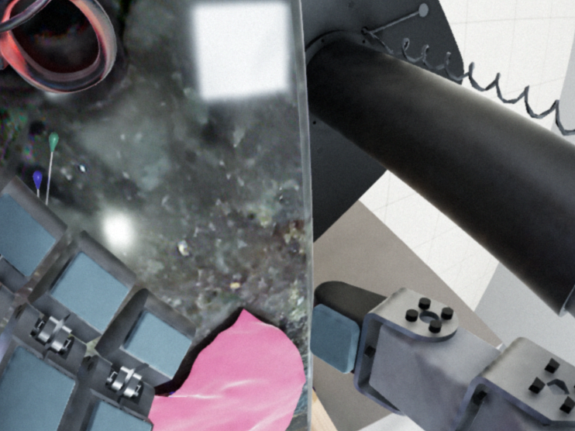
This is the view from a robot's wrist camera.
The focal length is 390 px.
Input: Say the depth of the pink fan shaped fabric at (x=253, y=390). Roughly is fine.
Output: About 29 cm
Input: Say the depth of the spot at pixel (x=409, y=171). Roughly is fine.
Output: About 47 cm
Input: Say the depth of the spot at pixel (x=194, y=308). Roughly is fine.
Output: About 21 cm
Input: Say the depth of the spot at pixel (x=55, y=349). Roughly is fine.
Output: About 11 cm
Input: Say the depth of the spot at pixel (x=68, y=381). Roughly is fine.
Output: About 10 cm
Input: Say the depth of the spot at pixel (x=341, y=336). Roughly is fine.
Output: About 12 cm
